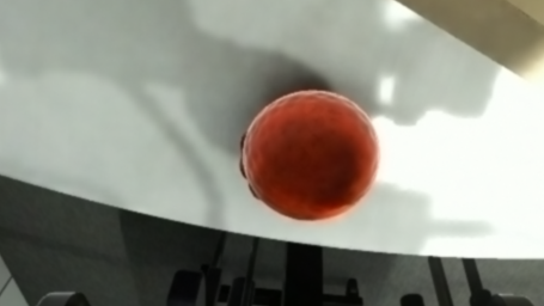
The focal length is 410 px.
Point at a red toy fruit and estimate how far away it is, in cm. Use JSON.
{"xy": [309, 178], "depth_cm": 11.1}
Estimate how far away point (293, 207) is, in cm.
12.0
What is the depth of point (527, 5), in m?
0.068
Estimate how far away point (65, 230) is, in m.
1.321
